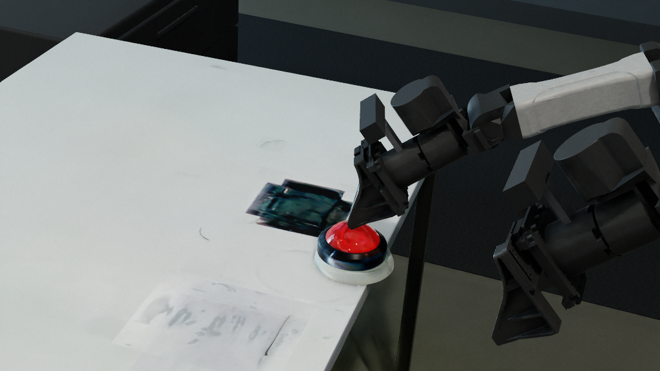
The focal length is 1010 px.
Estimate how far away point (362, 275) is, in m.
1.449
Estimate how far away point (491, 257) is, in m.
2.860
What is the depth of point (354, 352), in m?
2.473
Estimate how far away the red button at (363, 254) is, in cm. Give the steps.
Real size ≈ 11.4 cm
Edge pixels: (317, 247), (393, 259)
Size in pixels = √((393 - 317)² + (259 - 247)²) = 77 px
Distance = focal length · real size / size in pixels = 1010 · 11.4 / 77 = 149.5 cm
